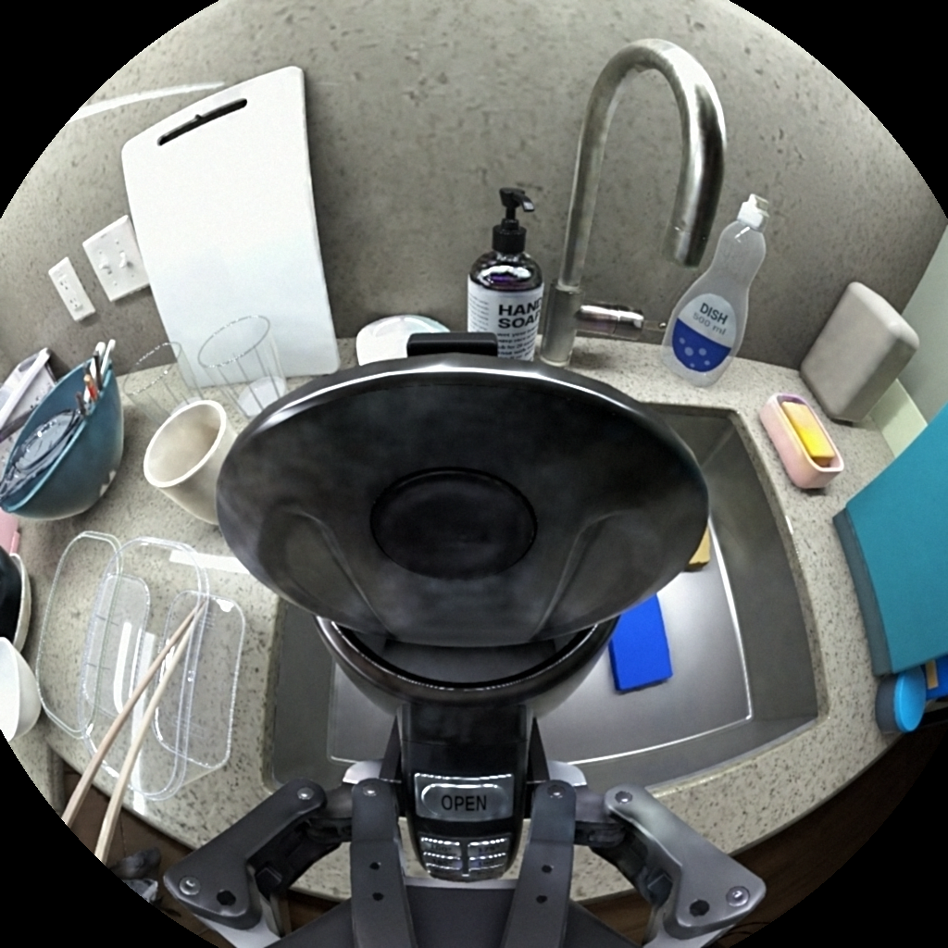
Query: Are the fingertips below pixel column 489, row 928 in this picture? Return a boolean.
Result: false
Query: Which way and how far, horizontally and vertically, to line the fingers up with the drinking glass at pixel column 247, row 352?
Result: left by 21.9 cm and up by 21.8 cm
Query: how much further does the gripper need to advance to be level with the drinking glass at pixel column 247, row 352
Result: 18.7 cm
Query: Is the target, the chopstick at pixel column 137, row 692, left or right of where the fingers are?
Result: left
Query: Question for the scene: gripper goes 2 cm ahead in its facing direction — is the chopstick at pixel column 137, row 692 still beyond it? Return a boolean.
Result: true
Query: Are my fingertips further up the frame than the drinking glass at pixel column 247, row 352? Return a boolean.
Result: false
